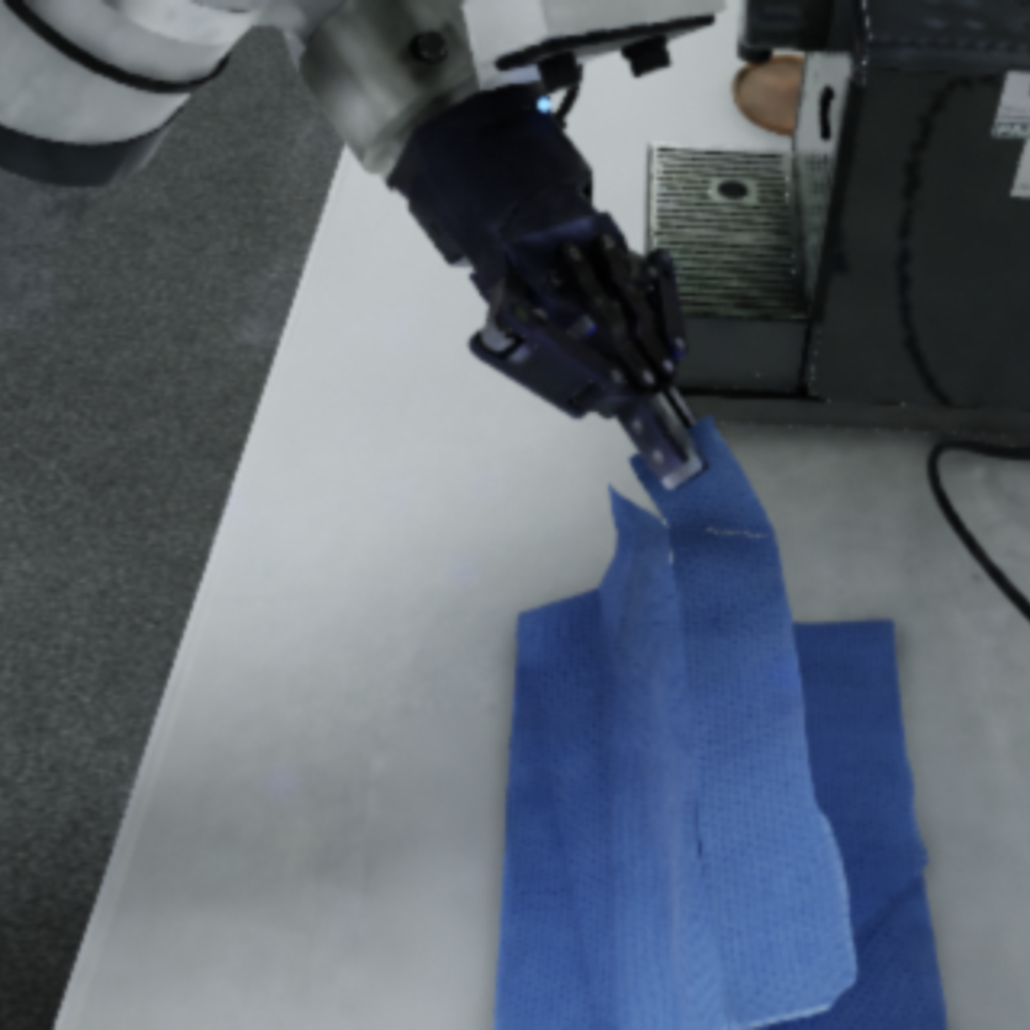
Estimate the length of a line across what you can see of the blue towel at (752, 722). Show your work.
Physical size ≈ 18.9 cm
Endpoints: (512, 722), (904, 722)
Size in the image = 904 - 512 = 392 px
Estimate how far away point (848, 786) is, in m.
0.676
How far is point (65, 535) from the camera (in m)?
1.872
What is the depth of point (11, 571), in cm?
182.7
